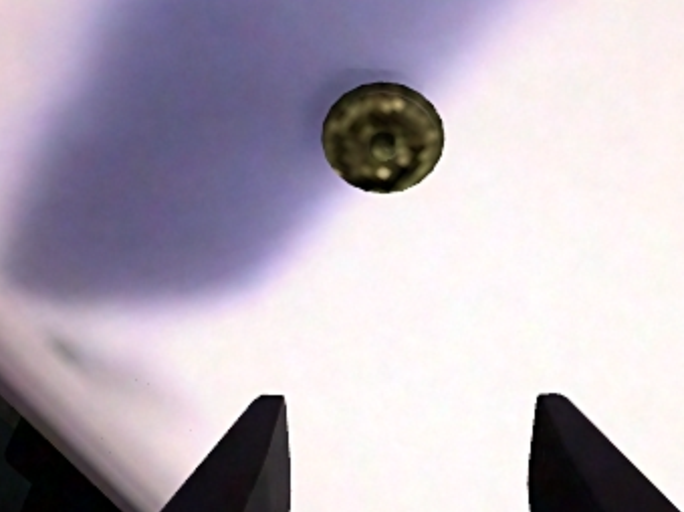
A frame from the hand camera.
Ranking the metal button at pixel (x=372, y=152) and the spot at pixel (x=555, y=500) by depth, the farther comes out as the metal button at pixel (x=372, y=152).
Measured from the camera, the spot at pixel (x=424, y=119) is 141 mm away.
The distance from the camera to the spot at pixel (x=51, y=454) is 788 mm.
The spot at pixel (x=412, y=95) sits 140 mm from the camera.
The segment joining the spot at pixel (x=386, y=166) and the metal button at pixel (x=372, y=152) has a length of 5 mm.
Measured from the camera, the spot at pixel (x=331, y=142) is 144 mm away.
